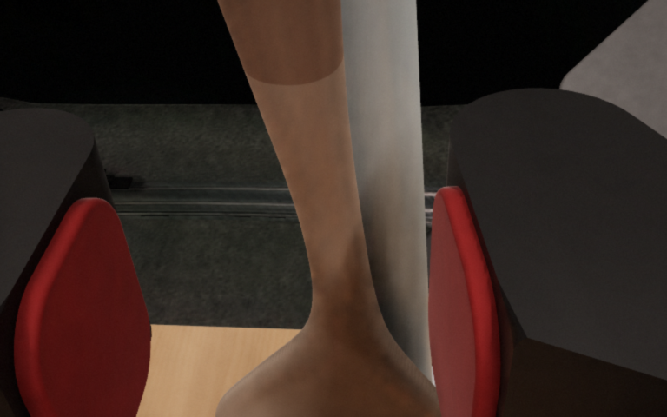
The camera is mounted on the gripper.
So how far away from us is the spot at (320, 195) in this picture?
121 millimetres
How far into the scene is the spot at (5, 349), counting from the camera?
72 millimetres
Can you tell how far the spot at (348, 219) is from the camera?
130 millimetres
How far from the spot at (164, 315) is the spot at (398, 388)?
1084 millimetres
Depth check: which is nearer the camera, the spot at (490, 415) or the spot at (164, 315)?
the spot at (490, 415)
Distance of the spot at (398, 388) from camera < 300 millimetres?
yes
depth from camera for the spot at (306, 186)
120 millimetres
